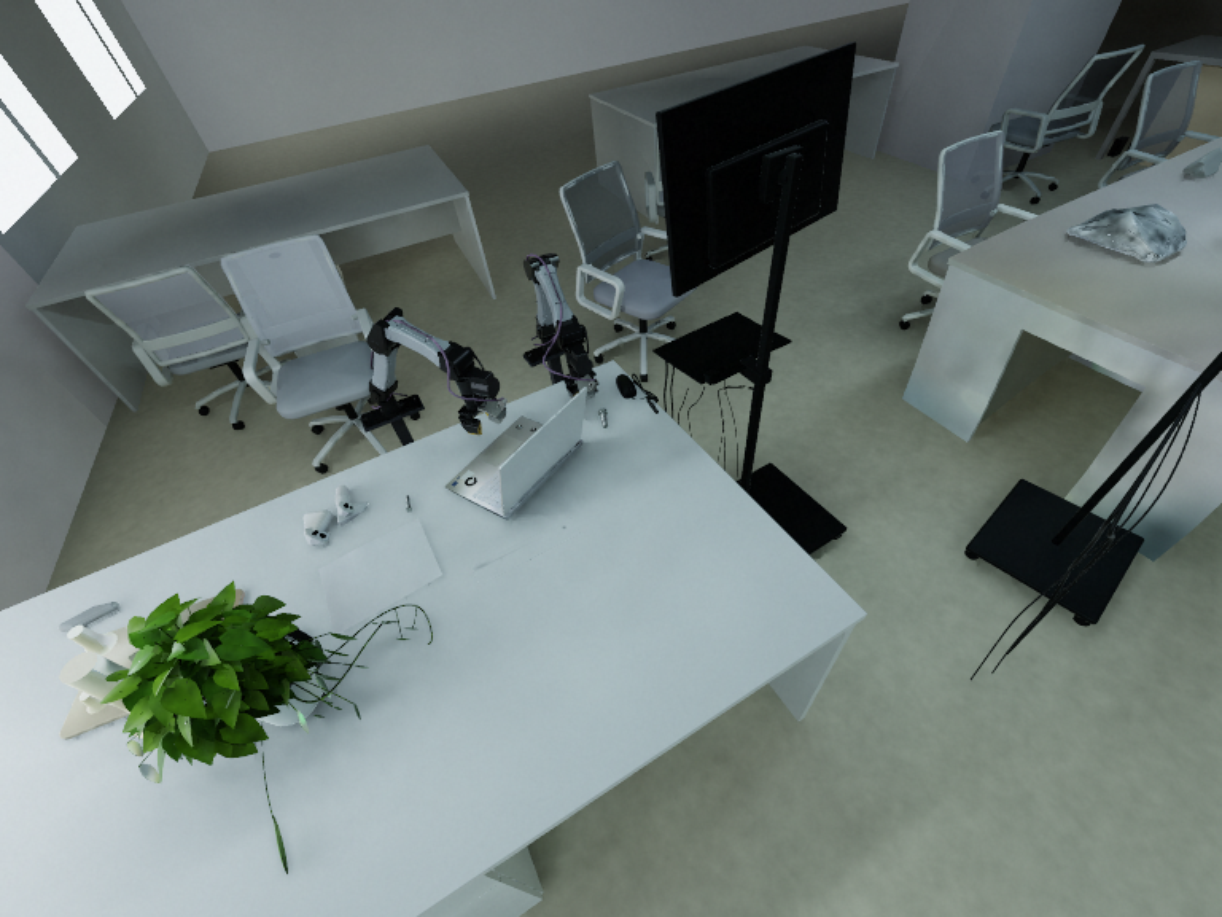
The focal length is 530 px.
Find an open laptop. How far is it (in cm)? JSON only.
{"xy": [519, 464], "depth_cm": 136.7}
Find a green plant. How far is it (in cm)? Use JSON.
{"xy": [255, 655], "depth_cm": 96.3}
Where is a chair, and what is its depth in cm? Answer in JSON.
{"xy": [307, 314], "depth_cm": 260.0}
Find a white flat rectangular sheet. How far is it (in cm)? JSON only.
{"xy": [369, 572], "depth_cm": 141.3}
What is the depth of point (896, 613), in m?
1.979
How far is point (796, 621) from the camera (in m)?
1.218
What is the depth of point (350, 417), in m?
2.808
